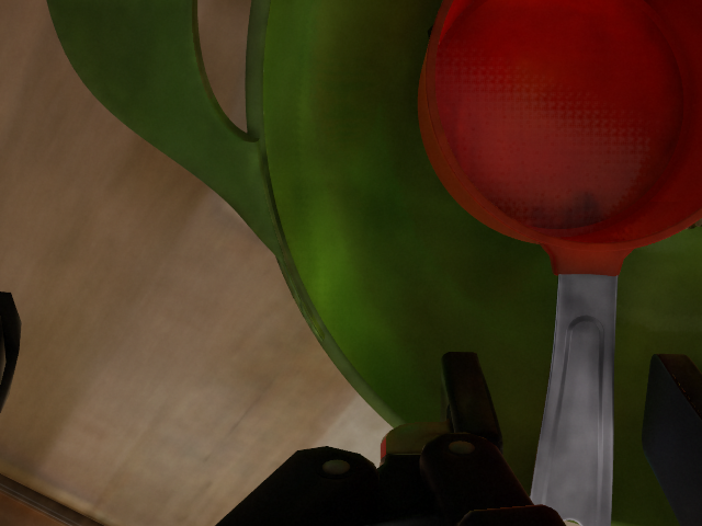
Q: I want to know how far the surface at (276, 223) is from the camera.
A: 15.9 cm.
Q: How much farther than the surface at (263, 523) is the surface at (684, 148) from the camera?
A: 10.2 cm.
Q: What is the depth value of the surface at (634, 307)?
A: 23.0 cm.
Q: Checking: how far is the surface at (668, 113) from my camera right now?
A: 20.7 cm.
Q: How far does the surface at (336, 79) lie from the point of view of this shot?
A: 19.2 cm.
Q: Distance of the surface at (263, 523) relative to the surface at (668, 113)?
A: 15.3 cm.
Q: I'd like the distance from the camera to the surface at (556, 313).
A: 17.6 cm.
